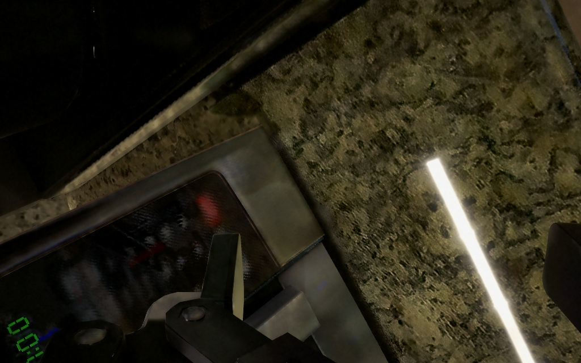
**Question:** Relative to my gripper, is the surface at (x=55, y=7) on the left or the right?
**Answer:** Left.

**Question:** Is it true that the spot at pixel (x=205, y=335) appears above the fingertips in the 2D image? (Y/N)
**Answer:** N.

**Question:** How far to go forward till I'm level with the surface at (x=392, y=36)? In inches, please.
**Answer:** 8.2 inches.

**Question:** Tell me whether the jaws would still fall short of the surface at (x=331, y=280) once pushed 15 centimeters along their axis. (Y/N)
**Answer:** Y.

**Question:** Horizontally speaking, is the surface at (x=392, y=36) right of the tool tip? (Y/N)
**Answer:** Y.

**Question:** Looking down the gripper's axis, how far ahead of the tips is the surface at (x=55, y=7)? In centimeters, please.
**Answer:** 27.1 centimeters.

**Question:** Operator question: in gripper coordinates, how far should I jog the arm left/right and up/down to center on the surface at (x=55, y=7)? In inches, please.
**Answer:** 7.3 inches left / 2.2 inches up.

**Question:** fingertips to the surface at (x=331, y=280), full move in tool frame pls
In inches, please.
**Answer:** 0.4 inches right / 5.2 inches down / 8.2 inches forward.

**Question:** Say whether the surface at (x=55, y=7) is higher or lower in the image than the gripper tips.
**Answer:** Higher.

